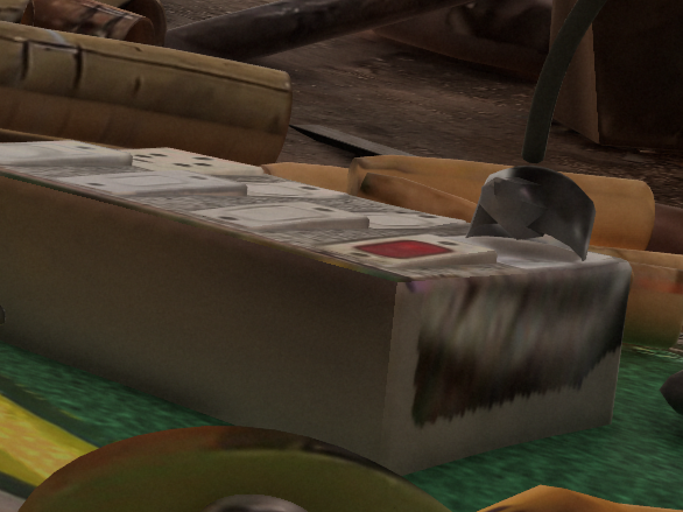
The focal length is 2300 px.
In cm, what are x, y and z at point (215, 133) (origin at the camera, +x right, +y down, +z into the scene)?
(-6.4, -6.2, 116.8)

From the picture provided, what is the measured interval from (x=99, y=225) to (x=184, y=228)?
0.098 feet

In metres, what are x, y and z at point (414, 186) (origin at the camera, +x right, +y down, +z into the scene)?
(0.027, -0.025, 0.839)

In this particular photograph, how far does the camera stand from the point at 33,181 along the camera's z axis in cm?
66.7

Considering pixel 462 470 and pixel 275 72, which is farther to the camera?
pixel 275 72

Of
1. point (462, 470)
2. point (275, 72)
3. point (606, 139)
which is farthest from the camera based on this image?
point (606, 139)

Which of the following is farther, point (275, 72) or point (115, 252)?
point (275, 72)

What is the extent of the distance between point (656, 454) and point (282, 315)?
0.145m

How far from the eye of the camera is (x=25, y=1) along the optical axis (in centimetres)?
120.8

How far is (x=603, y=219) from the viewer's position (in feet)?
2.976

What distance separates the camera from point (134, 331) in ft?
2.133

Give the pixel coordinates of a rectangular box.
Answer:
(435, 373)

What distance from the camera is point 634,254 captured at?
905 millimetres

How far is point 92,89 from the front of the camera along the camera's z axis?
1145mm

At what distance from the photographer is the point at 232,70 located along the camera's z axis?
1175 mm

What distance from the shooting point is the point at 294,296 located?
2.026 feet

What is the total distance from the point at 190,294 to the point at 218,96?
53.5 cm

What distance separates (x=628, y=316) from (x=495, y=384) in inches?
8.32
